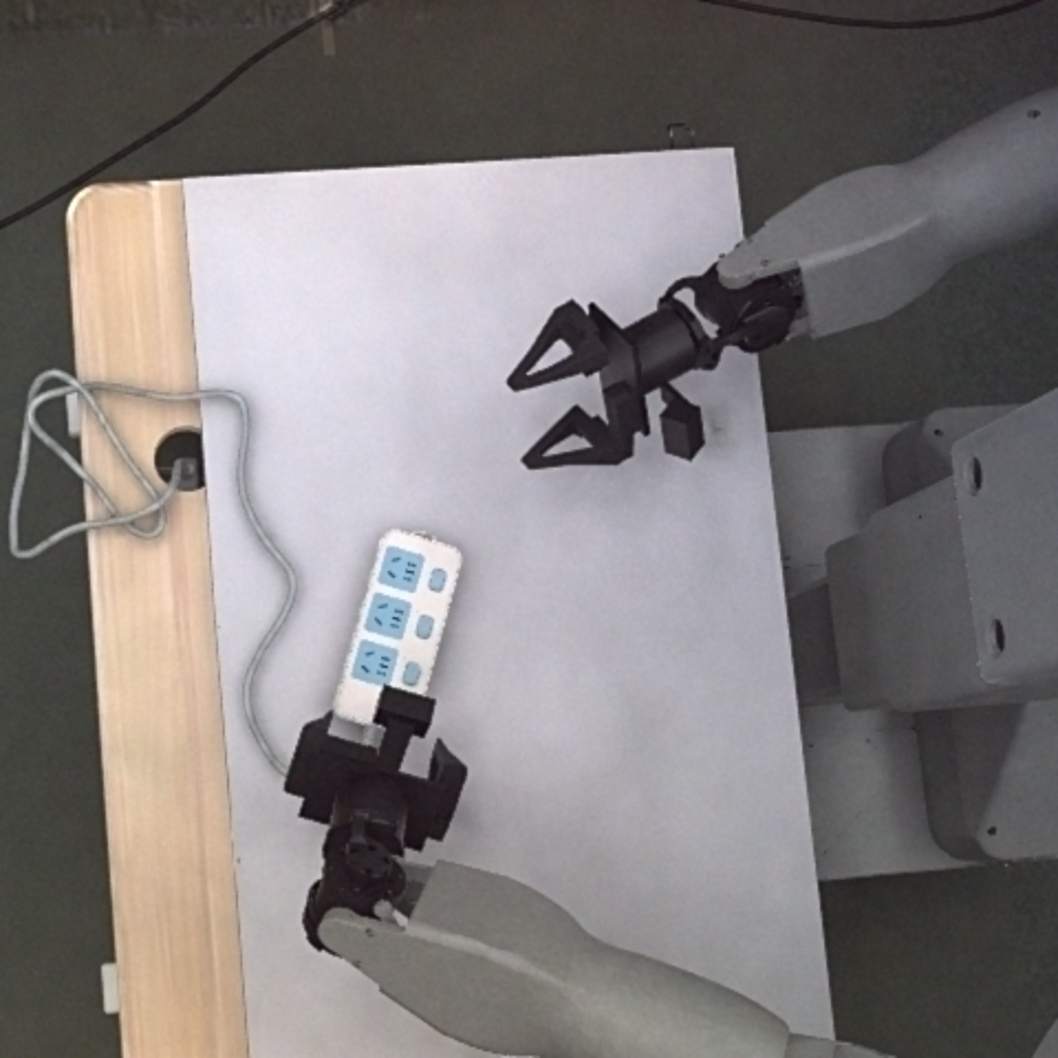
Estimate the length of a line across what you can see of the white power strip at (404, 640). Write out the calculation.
Real size ≈ 7.2 cm
Opposite edges: (355, 627), (436, 650)
Size in pixels = √((436 - 355)² + (650 - 627)²) = 84 px
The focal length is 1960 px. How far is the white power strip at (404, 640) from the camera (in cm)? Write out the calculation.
Depth = focal length × real size / size in pixels = 1960 × 7.2 / 84 = 168.0 cm
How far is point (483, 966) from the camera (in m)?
1.363
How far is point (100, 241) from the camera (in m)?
1.747
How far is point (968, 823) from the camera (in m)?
2.046
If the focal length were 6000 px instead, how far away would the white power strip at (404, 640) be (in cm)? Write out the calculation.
Depth = focal length × real size / size in pixels = 6000 × 7.2 / 84 = 514.3 cm
